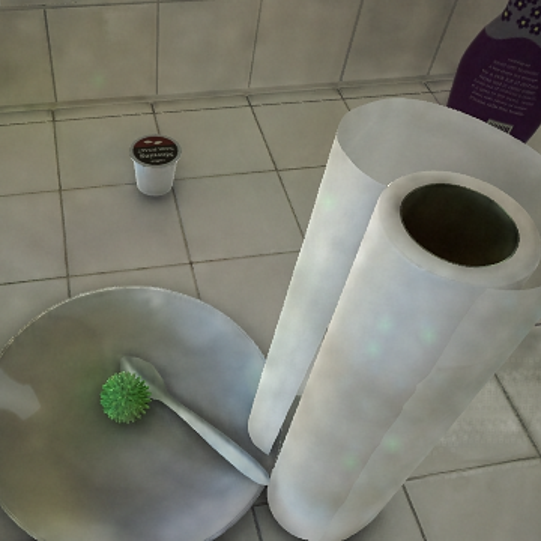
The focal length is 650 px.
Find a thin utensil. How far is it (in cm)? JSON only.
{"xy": [251, 472], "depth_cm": 43.4}
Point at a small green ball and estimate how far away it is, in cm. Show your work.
Location: (128, 389)
Edges: (126, 372), (126, 423)
Size in the image = 423 - 372 = 51 px
True size ≈ 3.7 cm
Distance = focal length × true size / size in the image = 650 × 3.7 / 51 = 47.2 cm
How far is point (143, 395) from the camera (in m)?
0.474
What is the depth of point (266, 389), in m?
0.411
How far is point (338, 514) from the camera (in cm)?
39.5
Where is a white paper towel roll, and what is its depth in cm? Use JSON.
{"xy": [374, 280], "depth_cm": 24.7}
